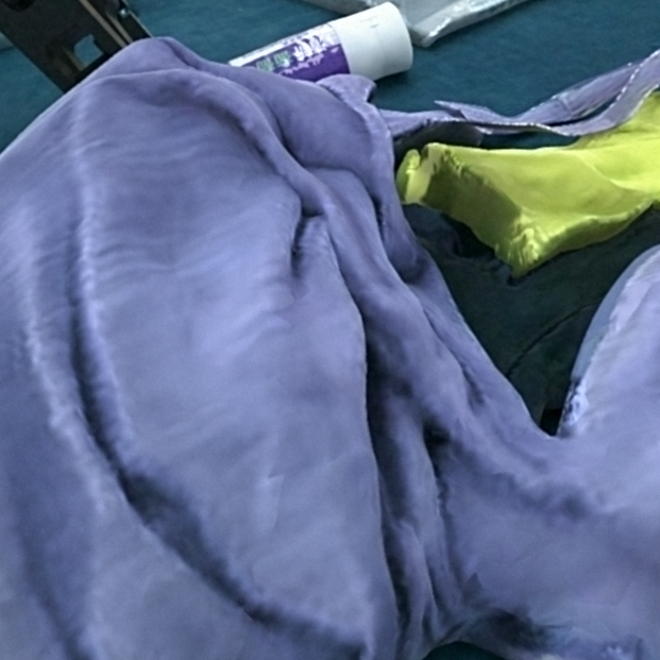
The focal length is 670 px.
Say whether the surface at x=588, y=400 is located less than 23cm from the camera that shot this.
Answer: Yes
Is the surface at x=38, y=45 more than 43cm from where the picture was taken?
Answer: No
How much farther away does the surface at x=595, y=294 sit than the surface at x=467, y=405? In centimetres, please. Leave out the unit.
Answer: 4.0
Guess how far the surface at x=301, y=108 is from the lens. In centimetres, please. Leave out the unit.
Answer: 14.9
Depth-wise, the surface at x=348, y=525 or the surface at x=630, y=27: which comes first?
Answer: surface at x=348, y=525
